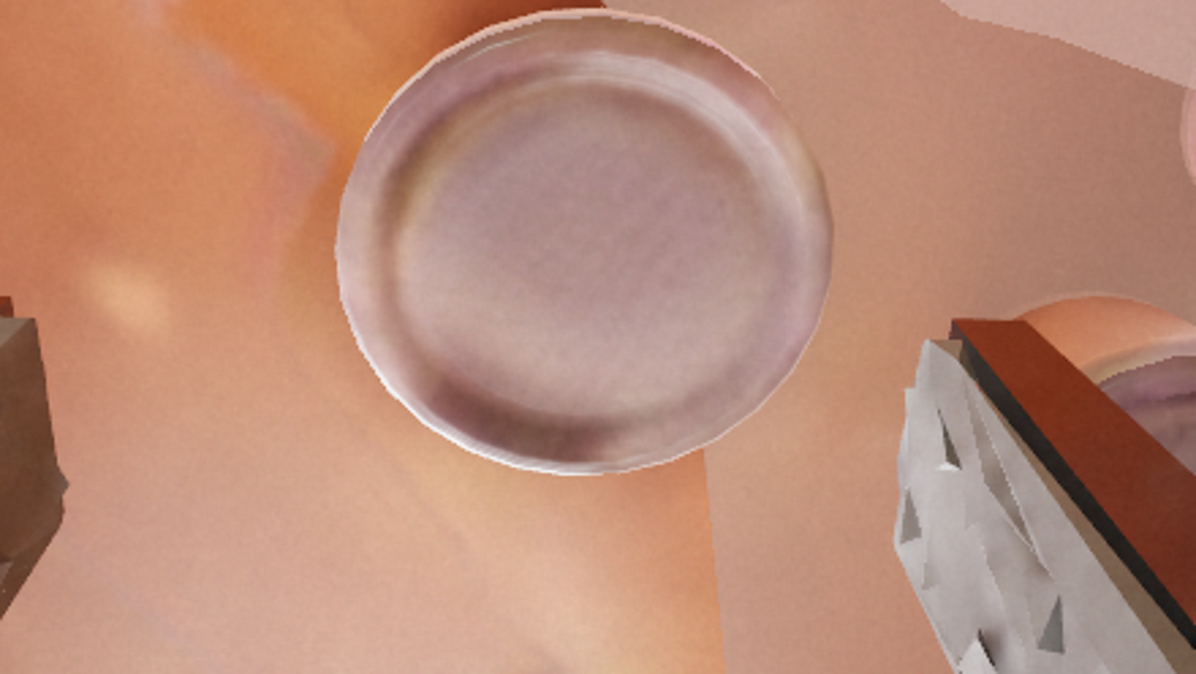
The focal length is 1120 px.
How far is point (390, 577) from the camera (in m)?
0.14
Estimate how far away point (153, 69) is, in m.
0.11
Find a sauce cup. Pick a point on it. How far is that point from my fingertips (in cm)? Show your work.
Where the fingertips would meet: at (476, 429), depth: about 7.1 cm
Sauce cup: at (493, 281), depth: about 9.4 cm
Forward = object depth - fingertip depth = 9.4 - 7.1 = 2.3 cm
Right of the fingertips: about 0.1 cm
Down from the fingertips: about -0.8 cm
Total distance = sqrt(forward^2 + right^2 + down^2) = sqrt(2.3^2 + 0.1^2 + (-0.8)^2) = 2.4 cm
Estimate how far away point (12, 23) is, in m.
0.11
